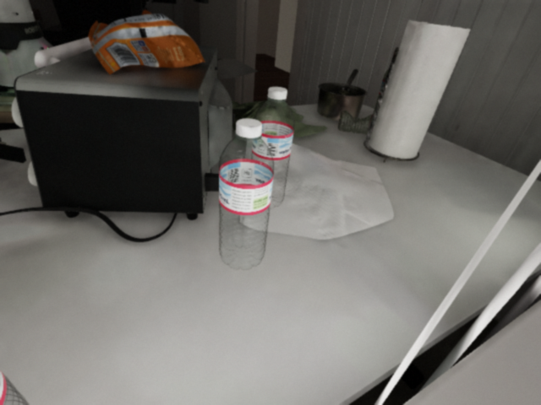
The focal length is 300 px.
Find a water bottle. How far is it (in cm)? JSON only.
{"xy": [237, 189], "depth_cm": 32.3}
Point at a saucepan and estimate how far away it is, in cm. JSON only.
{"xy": [326, 96], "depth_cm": 91.2}
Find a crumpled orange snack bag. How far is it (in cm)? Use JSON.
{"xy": [153, 38], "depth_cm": 42.9}
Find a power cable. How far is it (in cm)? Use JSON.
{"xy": [137, 240], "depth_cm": 42.3}
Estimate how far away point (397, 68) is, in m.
0.64
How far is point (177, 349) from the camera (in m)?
0.31
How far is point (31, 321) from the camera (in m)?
0.32
